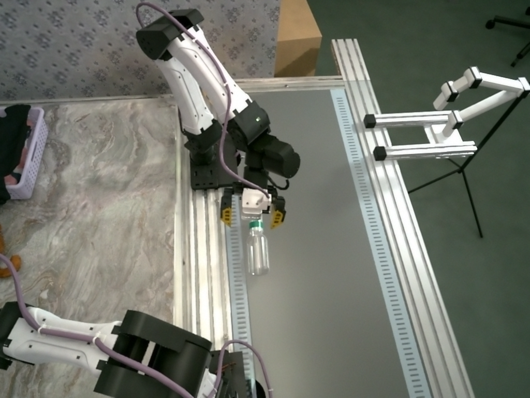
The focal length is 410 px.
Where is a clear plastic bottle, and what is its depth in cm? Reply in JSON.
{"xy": [259, 256], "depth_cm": 95.6}
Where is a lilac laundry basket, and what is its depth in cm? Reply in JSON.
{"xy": [26, 192], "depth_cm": 102.9}
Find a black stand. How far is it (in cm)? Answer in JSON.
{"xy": [485, 140], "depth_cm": 165.2}
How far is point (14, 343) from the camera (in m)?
0.521
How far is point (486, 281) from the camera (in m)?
1.847
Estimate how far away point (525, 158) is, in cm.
221.5
